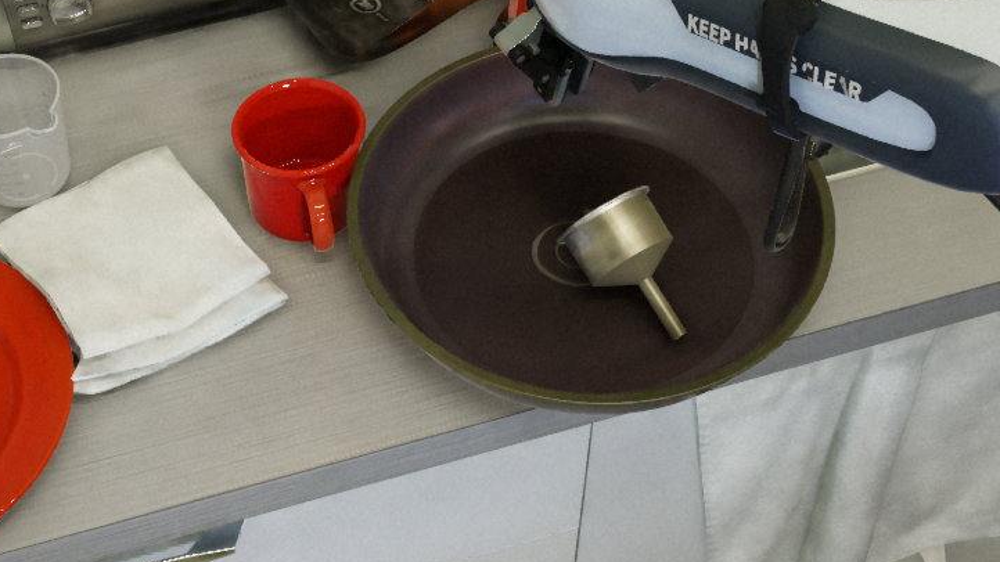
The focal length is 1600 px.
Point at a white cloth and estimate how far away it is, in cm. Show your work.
Pixel: (136, 274)
Edge pixels: (55, 313), (224, 216)
Apparent size = sqrt((224 - 55)^2 + (313 - 216)^2) = 195 px
Physical size ≈ 13.8 cm
Distance = focal length * physical size / apparent size = 1600 * 13.8 / 195 = 113.2 cm
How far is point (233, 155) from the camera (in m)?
1.182
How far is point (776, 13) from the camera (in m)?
0.623
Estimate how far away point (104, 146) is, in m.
1.198
